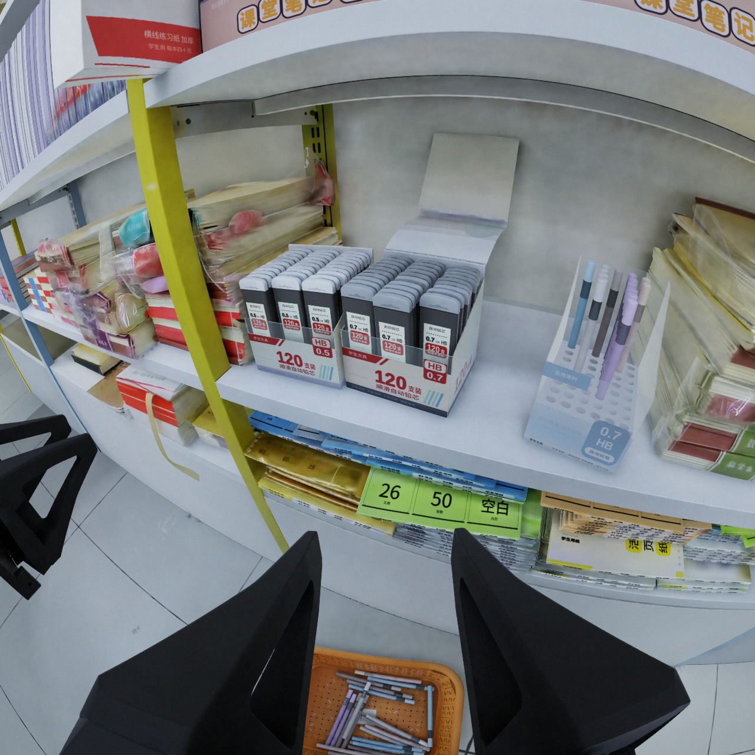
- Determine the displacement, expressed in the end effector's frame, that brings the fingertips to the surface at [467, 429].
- right: 76mm, down: 73mm and forward: 210mm
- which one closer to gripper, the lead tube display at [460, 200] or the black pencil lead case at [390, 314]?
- the black pencil lead case
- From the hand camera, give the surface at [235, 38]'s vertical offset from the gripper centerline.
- up: 270mm
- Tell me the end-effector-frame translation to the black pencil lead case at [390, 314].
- right: 6mm, up: 28mm and forward: 218mm
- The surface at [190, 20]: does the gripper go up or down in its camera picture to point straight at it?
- up
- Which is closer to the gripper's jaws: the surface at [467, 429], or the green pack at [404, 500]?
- the surface at [467, 429]
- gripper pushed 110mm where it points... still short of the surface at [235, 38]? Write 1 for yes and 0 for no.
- 1
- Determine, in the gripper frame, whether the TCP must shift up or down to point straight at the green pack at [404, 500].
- down
